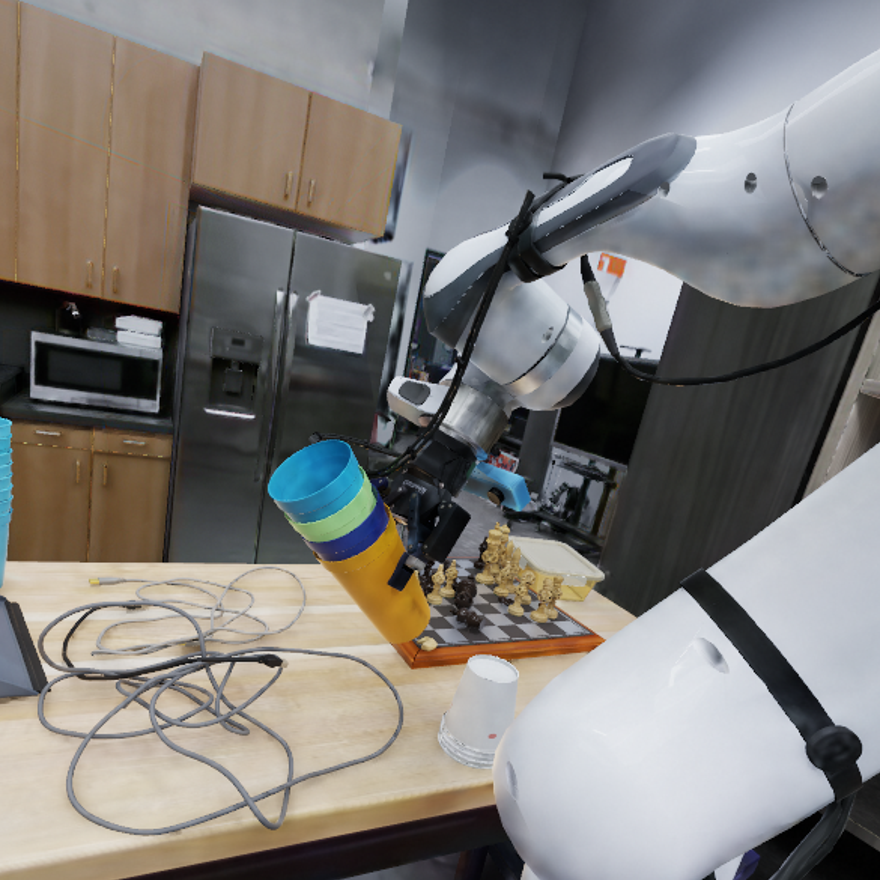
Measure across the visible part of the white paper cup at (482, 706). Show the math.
Physical span ≈ 10.7 cm
Opposite edges: (464, 747), (504, 660)
Span in the image = √((504 - 464)² + (747 - 660)²) = 96 px
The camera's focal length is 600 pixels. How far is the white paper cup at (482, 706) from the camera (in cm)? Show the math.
Distance from the camera = focal length × physical span / span in the image = 600 × 10.7 / 96 = 66.9 cm
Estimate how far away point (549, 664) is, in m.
0.92
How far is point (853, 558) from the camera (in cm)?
23.7
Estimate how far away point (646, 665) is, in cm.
27.1
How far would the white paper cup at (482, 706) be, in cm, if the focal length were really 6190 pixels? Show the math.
Distance from the camera = focal length × physical span / span in the image = 6190 × 10.7 / 96 = 689.9 cm
